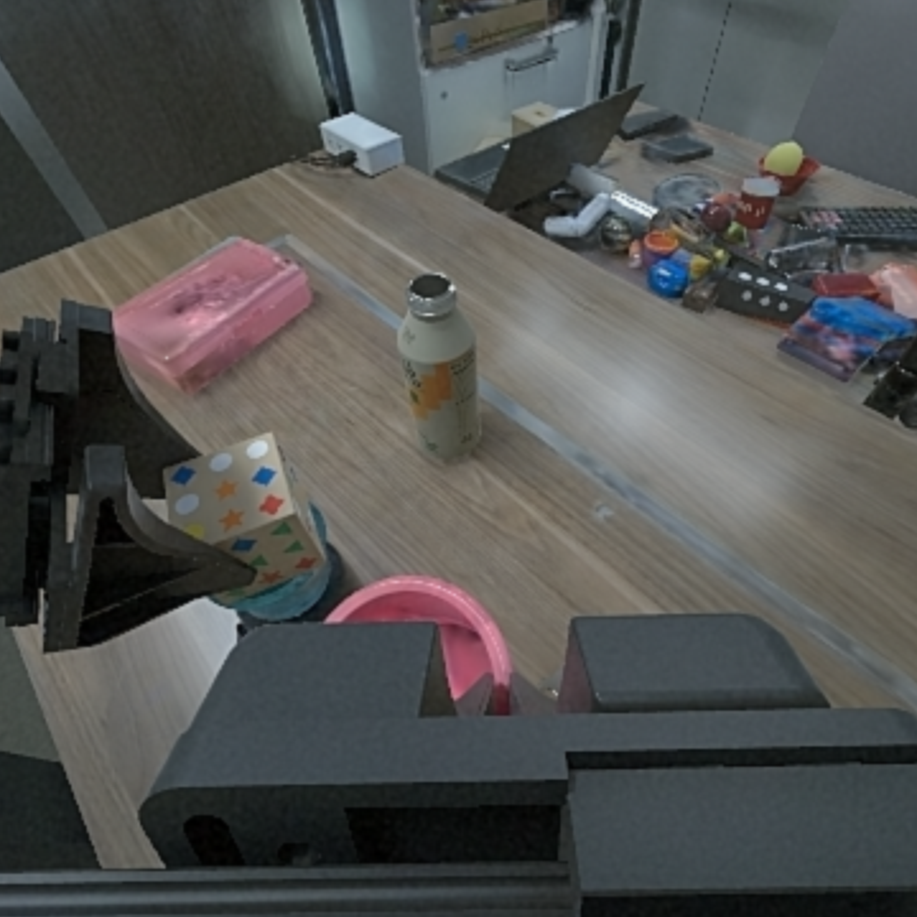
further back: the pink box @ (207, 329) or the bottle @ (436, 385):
the pink box
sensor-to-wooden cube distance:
25.4 cm
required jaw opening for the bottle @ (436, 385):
6.1 cm
